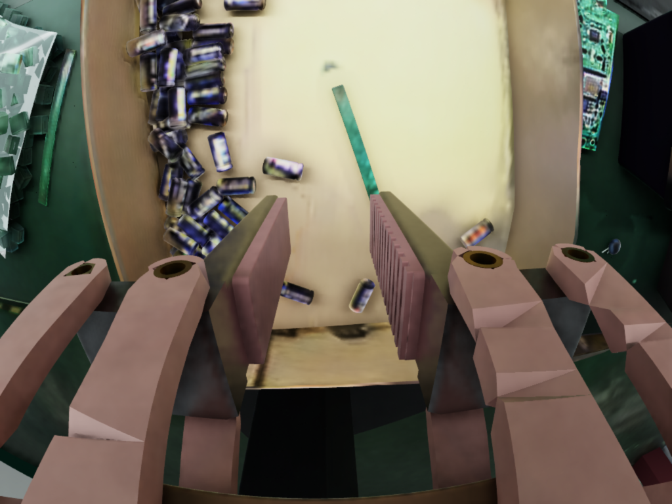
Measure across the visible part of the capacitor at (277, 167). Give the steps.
Physical size ≈ 1.8 cm
Endpoints: (263, 164), (302, 172)
Apparent size = √((302 − 263)² + (172 − 164)²) = 40 px
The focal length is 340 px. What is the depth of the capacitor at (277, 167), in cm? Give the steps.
Distance from the camera = focal length × physical size ÷ apparent size = 340 × 1.8 ÷ 40 = 15.3 cm
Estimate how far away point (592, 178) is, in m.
0.164
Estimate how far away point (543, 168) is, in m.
0.137
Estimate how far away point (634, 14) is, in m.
0.119
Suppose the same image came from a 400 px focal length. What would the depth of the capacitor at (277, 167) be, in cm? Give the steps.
Distance from the camera = focal length × physical size ÷ apparent size = 400 × 1.8 ÷ 40 = 18.0 cm
